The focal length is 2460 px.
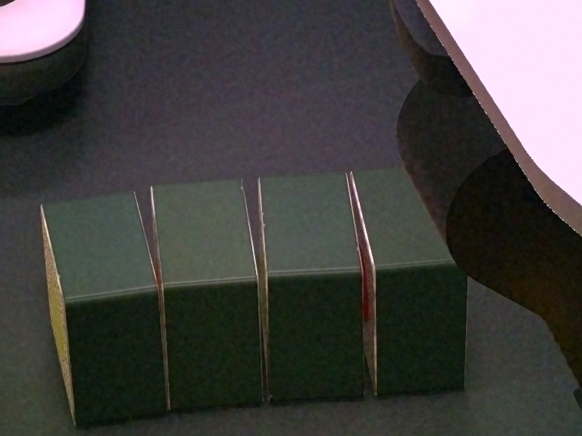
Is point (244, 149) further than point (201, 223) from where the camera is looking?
Yes

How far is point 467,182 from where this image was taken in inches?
10.35

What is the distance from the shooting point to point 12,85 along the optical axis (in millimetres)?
620

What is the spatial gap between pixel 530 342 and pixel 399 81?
0.110 meters

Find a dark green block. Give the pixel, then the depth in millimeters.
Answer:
(127, 328), 540 millimeters

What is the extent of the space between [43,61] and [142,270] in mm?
98

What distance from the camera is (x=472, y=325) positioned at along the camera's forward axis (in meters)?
0.581

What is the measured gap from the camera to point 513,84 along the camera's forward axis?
8.16 inches

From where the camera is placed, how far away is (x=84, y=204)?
559 millimetres

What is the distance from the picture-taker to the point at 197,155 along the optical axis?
63.6cm

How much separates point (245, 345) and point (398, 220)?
44mm

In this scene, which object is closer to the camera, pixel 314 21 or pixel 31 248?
pixel 31 248

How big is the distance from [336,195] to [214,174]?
0.248 ft

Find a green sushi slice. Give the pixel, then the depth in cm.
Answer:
(308, 283), 54.0 cm

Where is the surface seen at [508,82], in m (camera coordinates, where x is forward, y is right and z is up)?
(0.208, 0.018, 0.011)

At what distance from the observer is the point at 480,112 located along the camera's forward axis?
0.268m

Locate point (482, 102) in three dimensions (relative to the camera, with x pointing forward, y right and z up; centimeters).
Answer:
(21.1, 1.6, 1.0)

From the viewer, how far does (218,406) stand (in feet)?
1.834

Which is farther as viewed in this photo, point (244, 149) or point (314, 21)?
point (314, 21)
